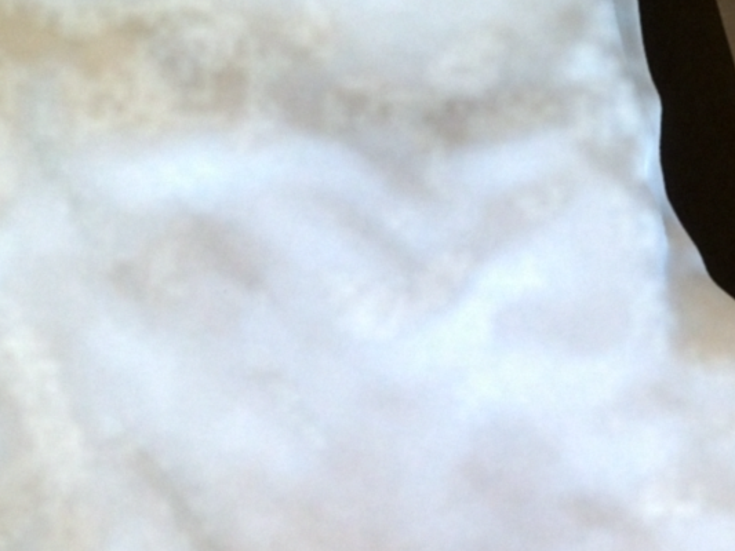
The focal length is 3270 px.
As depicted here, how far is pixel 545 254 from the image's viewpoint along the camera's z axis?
0.726 m

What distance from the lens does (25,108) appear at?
666 mm

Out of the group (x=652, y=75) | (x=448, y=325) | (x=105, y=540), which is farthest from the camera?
(x=652, y=75)

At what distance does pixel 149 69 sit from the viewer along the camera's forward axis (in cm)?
68.8

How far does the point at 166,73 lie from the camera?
2.265 feet

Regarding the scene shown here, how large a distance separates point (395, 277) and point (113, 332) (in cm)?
7.0

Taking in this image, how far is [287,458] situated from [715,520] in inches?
4.21

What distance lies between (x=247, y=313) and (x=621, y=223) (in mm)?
98

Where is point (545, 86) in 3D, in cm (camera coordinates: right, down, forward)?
(4.0, -4.3, 73.6)

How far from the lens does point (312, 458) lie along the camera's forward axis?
0.692 meters

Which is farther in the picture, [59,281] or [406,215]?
[406,215]

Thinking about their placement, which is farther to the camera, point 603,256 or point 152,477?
point 603,256

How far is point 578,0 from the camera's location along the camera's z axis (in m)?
0.743

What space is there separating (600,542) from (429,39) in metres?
0.118

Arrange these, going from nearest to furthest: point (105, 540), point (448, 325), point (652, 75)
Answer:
1. point (105, 540)
2. point (448, 325)
3. point (652, 75)

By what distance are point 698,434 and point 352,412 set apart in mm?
87

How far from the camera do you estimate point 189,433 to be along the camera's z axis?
0.678 metres

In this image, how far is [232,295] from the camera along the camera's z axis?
0.687 metres

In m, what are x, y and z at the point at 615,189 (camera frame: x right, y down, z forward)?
(0.056, -0.019, 0.738)

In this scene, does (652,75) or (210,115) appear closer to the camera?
(210,115)

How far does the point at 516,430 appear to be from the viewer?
71.9cm

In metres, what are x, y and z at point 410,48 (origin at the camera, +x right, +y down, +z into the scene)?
(0.009, -0.050, 0.725)
